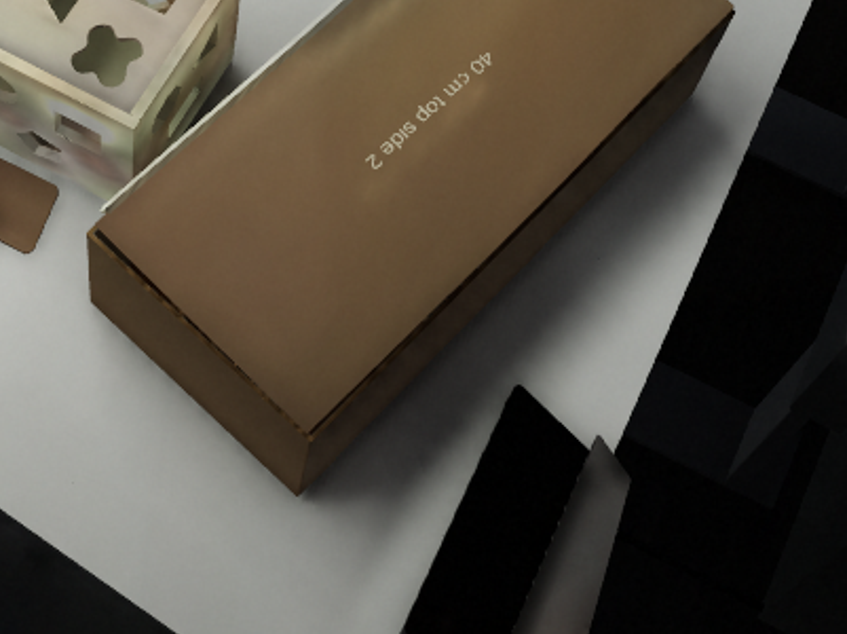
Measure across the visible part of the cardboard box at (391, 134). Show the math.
True size ≈ 22.3 cm
Edge pixels: (293, 38), (525, 265)
Size in pixels = sqrt((525 - 293)^2 + (265 - 38)^2) = 325 px
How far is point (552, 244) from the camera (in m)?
1.473
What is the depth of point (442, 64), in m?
1.377
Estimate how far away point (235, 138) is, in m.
1.337
